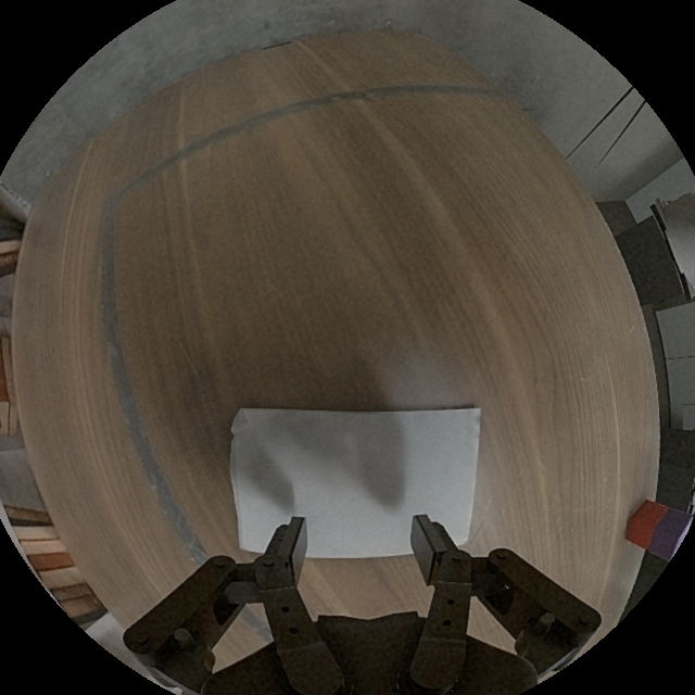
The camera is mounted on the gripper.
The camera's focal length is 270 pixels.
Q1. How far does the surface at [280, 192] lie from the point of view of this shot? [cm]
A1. From where the picture was taken, the surface at [280, 192] is about 16.3 cm away.

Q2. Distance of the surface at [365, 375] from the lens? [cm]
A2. The surface at [365, 375] has a depth from the camera of 15.1 cm.

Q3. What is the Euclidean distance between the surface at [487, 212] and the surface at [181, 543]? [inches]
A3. The surface at [181, 543] lies at a distance from the surface at [487, 212] of about 13.4 in.

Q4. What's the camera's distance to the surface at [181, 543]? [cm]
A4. Seen from the camera, the surface at [181, 543] lies at a depth of 13.6 cm.

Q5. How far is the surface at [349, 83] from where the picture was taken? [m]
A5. Seen from the camera, the surface at [349, 83] lies at a depth of 0.180 m.

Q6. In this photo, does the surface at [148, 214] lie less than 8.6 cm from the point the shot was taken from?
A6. nope

